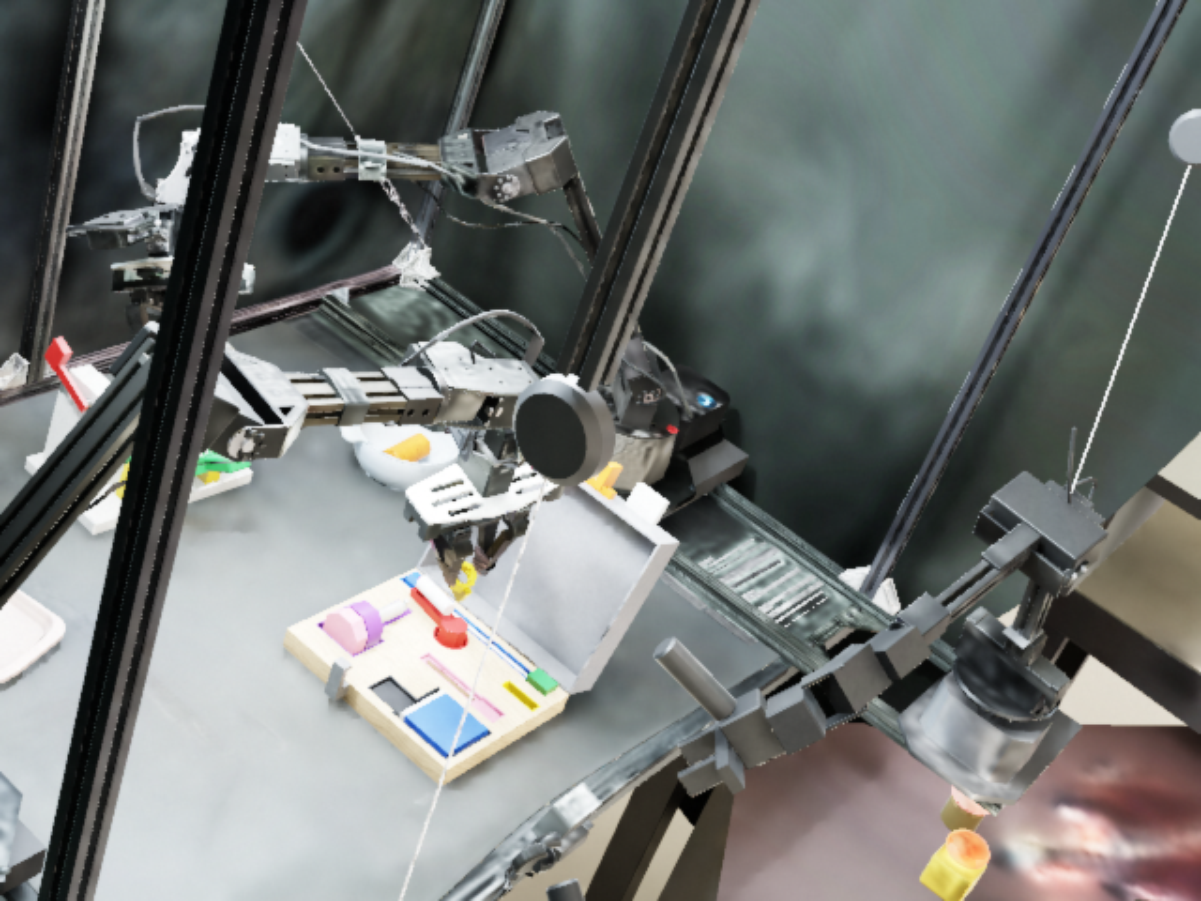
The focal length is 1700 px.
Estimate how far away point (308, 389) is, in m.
1.254
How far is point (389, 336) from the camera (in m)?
2.070
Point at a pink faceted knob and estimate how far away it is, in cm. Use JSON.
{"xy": [353, 637], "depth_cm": 157.6}
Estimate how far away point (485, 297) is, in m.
2.219
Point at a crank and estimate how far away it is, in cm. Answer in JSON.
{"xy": [447, 627], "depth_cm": 163.3}
